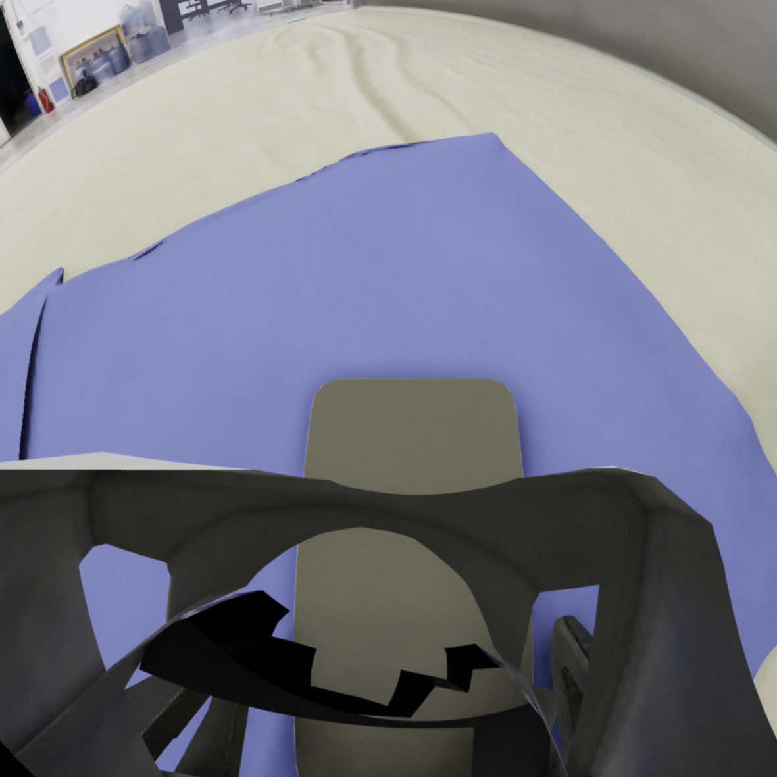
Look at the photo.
Operator: Sideways, where's pixel (342, 425) compared to the fingertips?
Robot: Left: 0.023 m.
Operator: What's the fingertip-to-target distance if the target is pixel (256, 292)?
Robot: ~0.174 m.
Operator: For alignment with pixel (321, 335), how should the TCP move across and up or down in its own frame?
Robot: Left: 0.041 m, up: 0.063 m.
Operator: How far back from the lens is pixel (321, 335)?
Robot: ~0.176 m.
Operator: What is the up/down distance the TCP must travel in the tool frame to align with pixel (342, 425)?
Robot: Up: 0.042 m.
